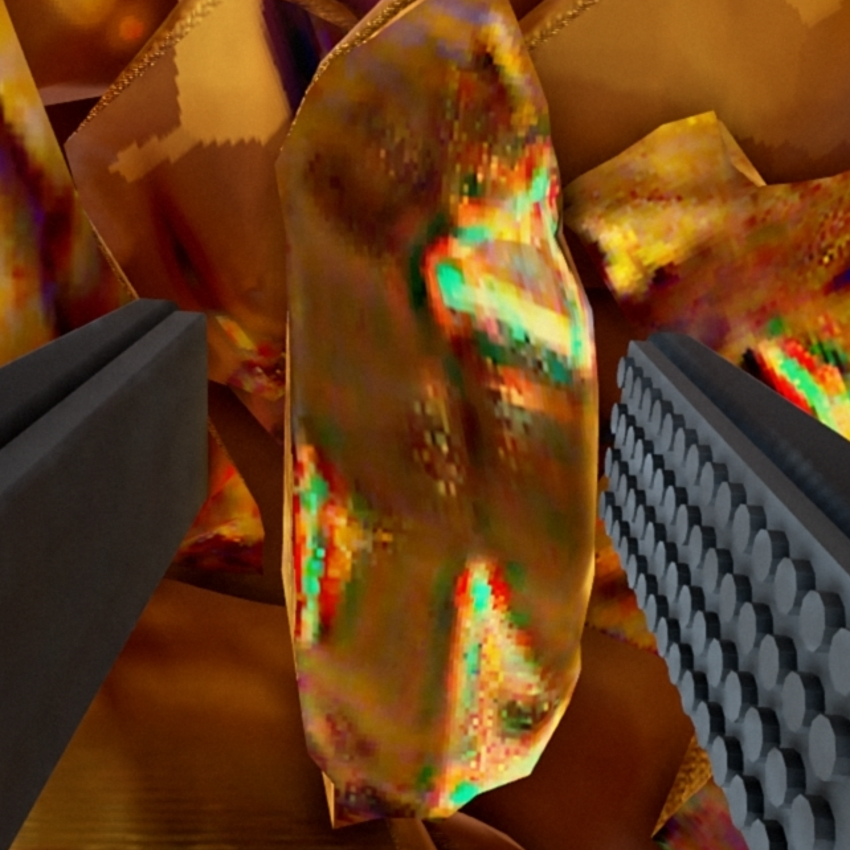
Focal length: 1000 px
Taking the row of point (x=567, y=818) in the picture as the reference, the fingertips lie above it.
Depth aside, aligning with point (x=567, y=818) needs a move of 2.4 cm to the right and 7.2 cm down.
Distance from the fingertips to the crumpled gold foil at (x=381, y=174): 2.7 cm.
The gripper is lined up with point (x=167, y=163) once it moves 3.4 cm to the left and 2.4 cm up.
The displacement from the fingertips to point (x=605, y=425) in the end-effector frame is 2.8 cm to the right, 1.2 cm down and 3.7 cm forward.
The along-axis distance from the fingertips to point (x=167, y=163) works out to 4.5 cm.
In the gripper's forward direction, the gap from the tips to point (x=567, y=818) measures 2.5 cm.
